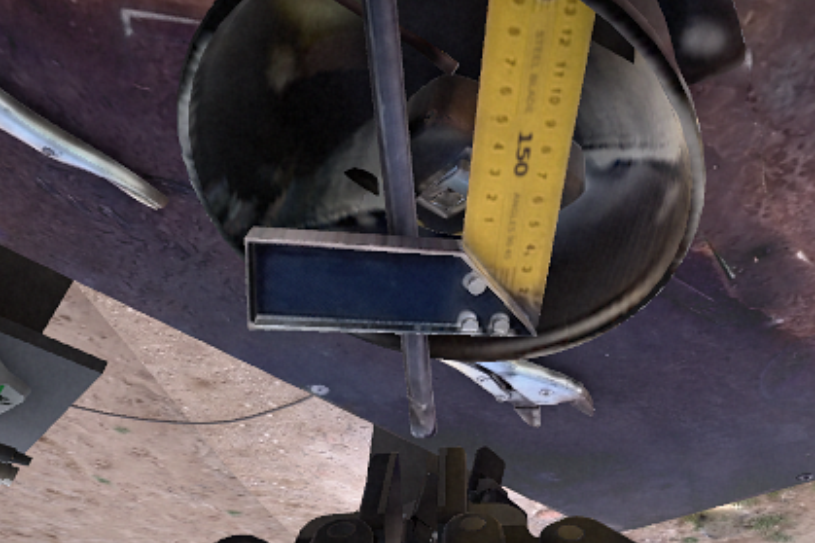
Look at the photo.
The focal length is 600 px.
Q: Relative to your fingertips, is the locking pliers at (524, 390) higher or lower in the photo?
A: The locking pliers at (524, 390) is higher in the photo.
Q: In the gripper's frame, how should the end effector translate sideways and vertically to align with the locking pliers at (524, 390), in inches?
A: Move 2.7 inches right and 2.9 inches down.
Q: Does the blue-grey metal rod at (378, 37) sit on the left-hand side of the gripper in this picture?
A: Yep.
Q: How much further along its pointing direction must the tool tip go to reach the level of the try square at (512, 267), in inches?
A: Approx. 3.8 inches.
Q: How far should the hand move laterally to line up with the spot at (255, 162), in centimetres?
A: Estimate: 7.1 centimetres left.
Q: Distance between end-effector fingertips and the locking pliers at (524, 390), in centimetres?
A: Around 31.9 centimetres, I'd say.
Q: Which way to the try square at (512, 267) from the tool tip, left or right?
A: The try square at (512, 267)? right.
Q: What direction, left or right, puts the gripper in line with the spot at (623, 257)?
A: From what I can see, right.
